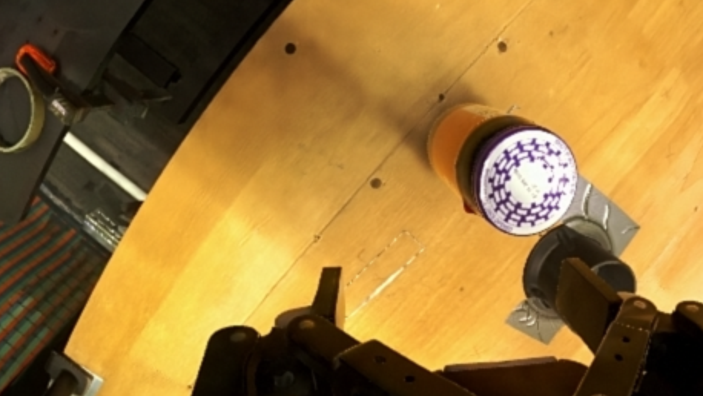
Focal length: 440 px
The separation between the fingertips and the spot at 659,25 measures three hundred sixty-seven millimetres.
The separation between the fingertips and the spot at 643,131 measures three hundred twenty-eight millimetres.
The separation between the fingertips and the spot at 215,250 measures two hundred sixty-four millimetres.
